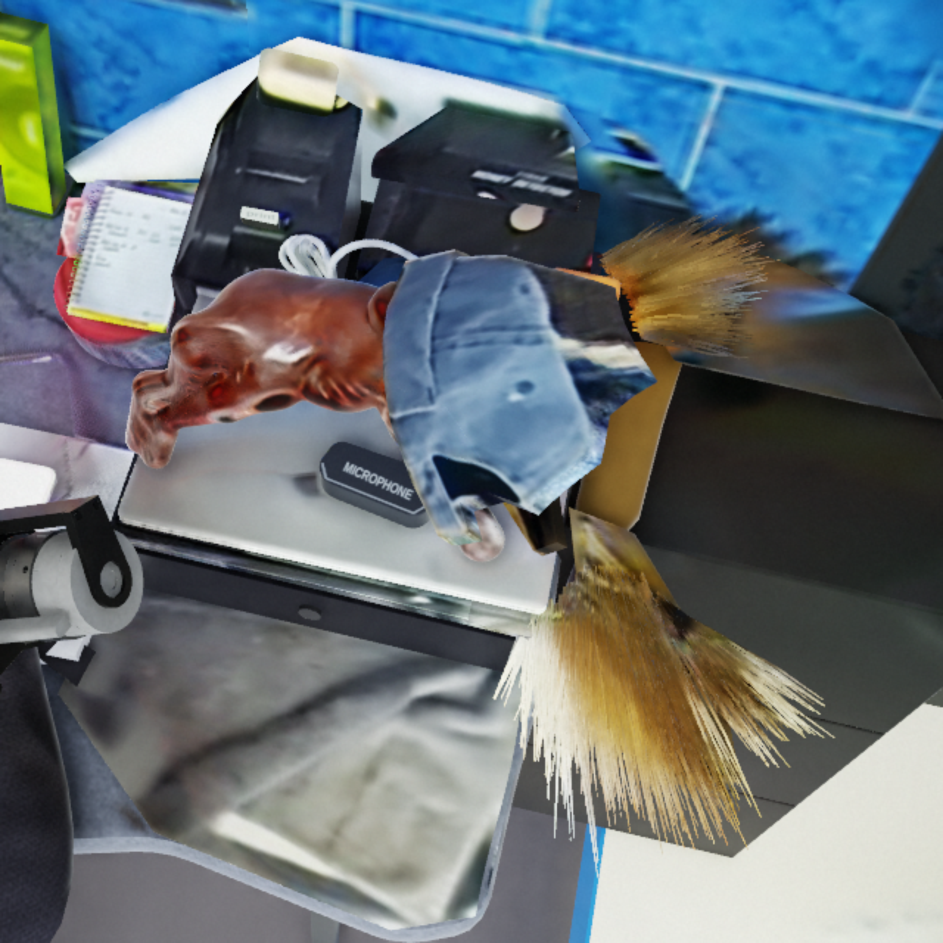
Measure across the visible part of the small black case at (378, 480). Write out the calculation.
True size: about 4.3 cm
Opposite edges: (366, 511), (388, 457)
Apparent size = sqrt((388 - 366)^2 + (511 - 457)^2) = 58 px
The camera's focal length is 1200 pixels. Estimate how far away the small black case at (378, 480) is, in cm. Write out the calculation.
Distance = focal length * true size / apparent size = 1200 * 4.3 / 58 = 89.0 cm
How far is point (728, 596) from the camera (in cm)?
101.3
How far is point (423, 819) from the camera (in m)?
0.878
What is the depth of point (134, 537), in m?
0.881
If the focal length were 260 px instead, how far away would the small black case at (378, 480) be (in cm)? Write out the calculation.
Distance = focal length * true size / apparent size = 260 * 4.3 / 58 = 19.3 cm
